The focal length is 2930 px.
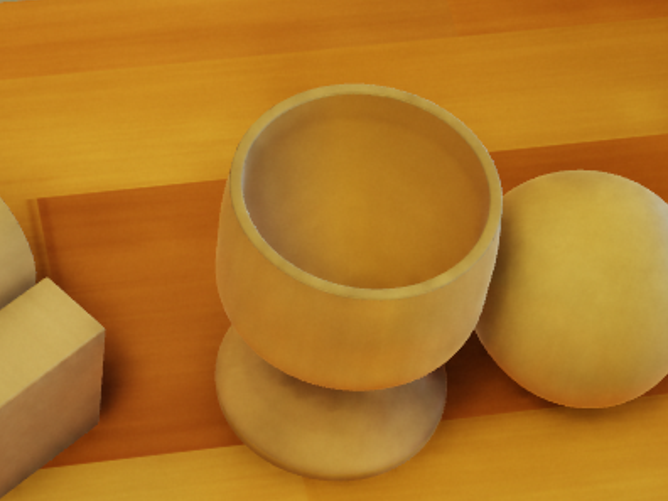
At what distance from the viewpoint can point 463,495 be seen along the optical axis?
0.519m

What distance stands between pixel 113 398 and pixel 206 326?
0.024 metres

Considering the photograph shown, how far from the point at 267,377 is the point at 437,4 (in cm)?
10.8

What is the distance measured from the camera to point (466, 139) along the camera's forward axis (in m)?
0.493

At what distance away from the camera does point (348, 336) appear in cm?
47.7

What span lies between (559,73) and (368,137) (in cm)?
8.9

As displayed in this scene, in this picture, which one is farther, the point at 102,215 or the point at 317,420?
the point at 102,215

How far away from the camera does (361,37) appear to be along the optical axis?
0.582 meters

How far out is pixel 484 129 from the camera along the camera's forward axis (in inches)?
22.47

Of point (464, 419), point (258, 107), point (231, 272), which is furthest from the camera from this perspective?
point (258, 107)

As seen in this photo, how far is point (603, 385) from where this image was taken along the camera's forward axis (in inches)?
20.14

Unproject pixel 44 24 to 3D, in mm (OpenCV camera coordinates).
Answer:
(-57, -45, 575)

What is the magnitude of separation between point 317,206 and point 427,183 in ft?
0.063

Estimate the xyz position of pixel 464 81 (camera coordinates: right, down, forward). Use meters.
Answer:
(0.026, -0.033, 0.578)

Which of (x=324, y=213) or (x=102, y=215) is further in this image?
(x=102, y=215)

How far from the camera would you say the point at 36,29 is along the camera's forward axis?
57.4 cm

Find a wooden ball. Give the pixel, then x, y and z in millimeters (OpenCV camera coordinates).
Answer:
[550, 311], at (37, 10, 504)

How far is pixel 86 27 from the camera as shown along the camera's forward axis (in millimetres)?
576
